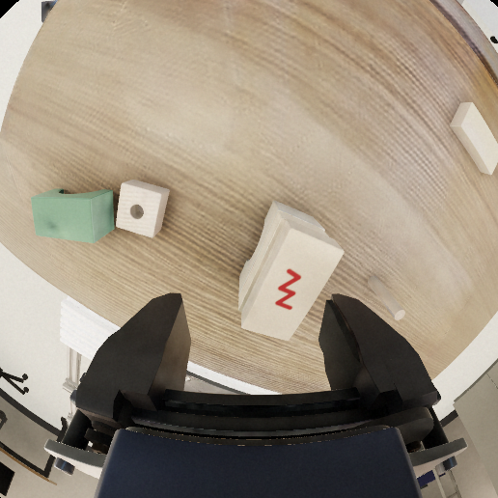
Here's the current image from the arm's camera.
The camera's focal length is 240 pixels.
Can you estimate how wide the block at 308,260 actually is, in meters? Approximately 0.032 m.
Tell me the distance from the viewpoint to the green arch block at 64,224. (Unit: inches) Estimated at 4.9 in.
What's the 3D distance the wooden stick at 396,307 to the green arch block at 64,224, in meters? Somewhere around 0.232 m.
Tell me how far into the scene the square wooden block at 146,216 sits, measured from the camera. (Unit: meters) 0.139 m, roughly.
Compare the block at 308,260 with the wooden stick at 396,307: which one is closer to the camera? The block is closer to the camera.
